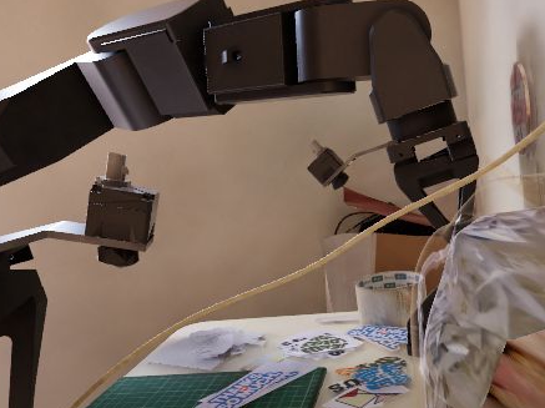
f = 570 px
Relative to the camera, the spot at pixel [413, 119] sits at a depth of 46.0 centimeters.
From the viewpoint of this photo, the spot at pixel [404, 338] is 58.0 centimeters away.
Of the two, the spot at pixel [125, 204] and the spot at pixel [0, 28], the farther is the spot at pixel [0, 28].
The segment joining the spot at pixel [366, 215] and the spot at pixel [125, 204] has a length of 84.9 centimeters.
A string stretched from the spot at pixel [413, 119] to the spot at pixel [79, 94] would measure 40.2 centimeters.
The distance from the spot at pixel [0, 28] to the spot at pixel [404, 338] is 102.0 centimeters.
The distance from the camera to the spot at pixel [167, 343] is 69.3 centimeters.
